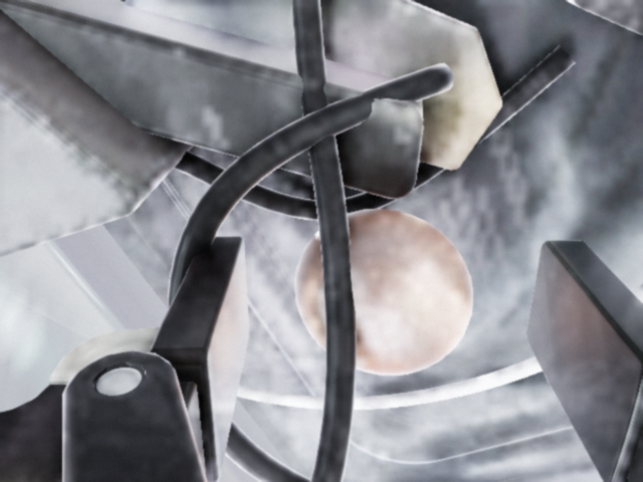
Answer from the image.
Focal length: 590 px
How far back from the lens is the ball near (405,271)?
9.8 cm.
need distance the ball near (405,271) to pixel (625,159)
6.3 cm.
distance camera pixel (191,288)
8.6 cm.
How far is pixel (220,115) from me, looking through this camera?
10.9 cm.
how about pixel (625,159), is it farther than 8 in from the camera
No.
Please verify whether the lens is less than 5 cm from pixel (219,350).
No.
